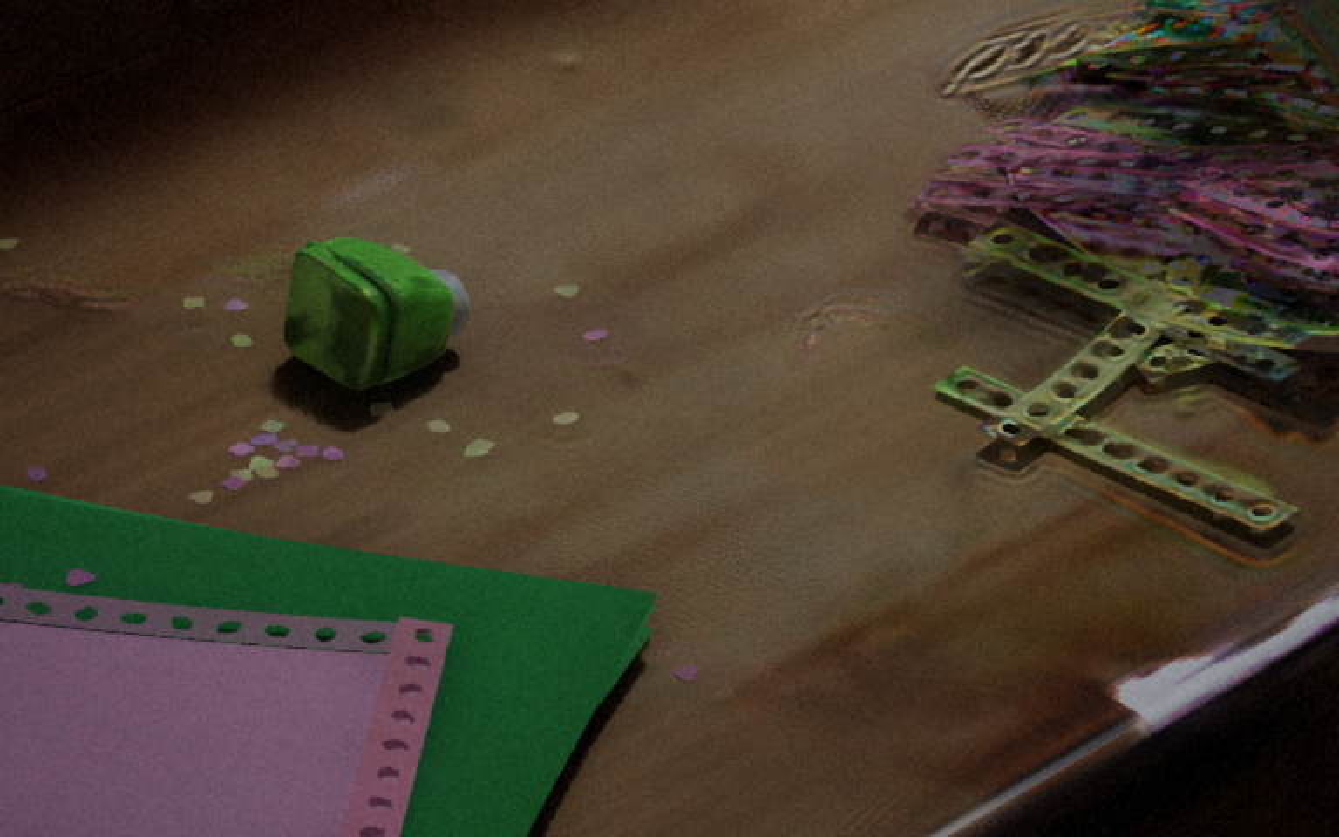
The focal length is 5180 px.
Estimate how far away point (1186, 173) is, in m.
1.187
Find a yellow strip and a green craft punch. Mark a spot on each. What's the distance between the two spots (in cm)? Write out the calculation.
Yellow strip: pixel (1134, 455), depth ≈ 111.5 cm
Green craft punch: pixel (382, 318), depth ≈ 113.0 cm
Gap in the image plane ≈ 16.5 cm
Depth gap = 113.0 - 111.5 = 1.5 cm
Distance = √(gap in the image plane² + depth gap²) = √(16.5² + 1.5²) = 16.6 cm
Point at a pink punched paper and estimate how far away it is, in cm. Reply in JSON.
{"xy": [203, 628], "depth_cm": 104.8}
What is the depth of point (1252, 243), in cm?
115.3
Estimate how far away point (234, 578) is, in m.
1.071
